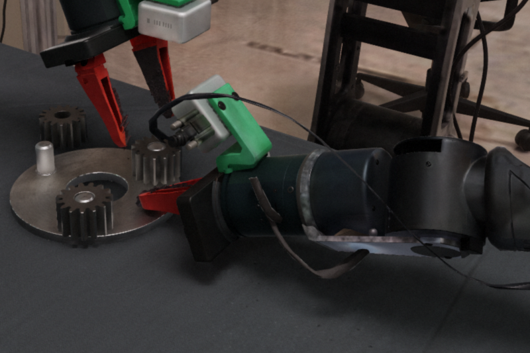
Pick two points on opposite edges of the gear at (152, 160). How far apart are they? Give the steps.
Real span: about 4.2 cm
Opposite edges: (131, 160), (182, 160)
Apparent span = 182 - 131 = 51 px
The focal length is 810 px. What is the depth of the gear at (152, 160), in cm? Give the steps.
Depth = focal length * real span / apparent span = 810 * 4.2 / 51 = 66.7 cm
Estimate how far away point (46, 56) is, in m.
0.603
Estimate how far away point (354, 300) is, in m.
0.564
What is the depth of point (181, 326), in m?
0.532
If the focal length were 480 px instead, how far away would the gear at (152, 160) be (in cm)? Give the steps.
Depth = focal length * real span / apparent span = 480 * 4.2 / 51 = 39.5 cm
